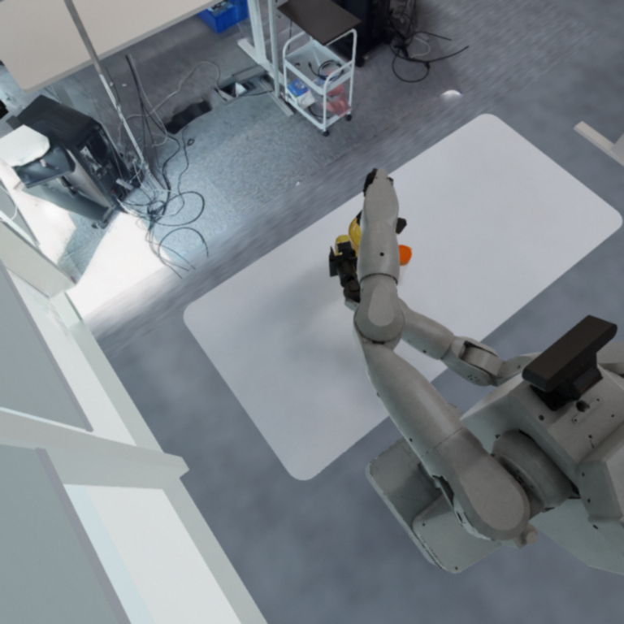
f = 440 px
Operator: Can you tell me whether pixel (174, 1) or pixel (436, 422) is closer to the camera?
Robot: pixel (436, 422)
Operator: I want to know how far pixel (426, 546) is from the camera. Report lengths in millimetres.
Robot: 1716
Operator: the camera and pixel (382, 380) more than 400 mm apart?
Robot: Yes.
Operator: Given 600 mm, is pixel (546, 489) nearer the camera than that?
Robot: No.
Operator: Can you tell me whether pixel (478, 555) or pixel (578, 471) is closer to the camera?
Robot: pixel (578, 471)
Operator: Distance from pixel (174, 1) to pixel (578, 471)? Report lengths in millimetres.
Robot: 2760
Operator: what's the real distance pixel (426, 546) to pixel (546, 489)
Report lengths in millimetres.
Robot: 1108
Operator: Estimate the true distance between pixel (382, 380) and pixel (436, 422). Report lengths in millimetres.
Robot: 136
